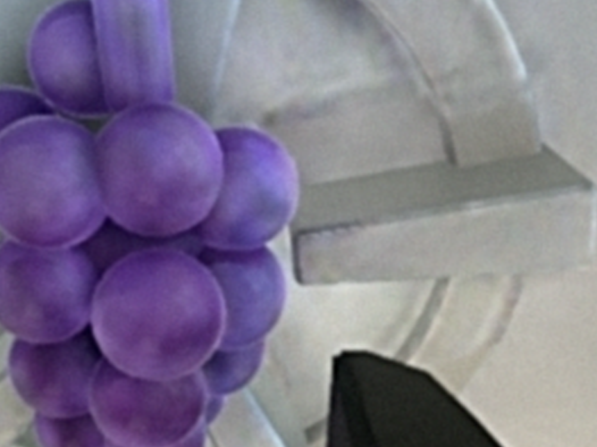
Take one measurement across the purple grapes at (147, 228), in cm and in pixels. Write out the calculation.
Actual span ≈ 4.2 cm
Endpoints: (4, 329), (274, 139)
Apparent span = √((274 - 4)² + (329 - 139)²) = 330 px
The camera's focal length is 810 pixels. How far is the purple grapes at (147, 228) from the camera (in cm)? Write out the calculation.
Distance from the camera = focal length × actual span / apparent span = 810 × 4.2 / 330 = 10.3 cm
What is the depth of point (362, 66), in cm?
13.1
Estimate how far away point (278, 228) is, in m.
0.105
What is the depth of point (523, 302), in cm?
15.1
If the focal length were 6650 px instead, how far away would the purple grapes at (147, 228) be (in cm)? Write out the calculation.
Distance from the camera = focal length × actual span / apparent span = 6650 × 4.2 / 330 = 84.6 cm
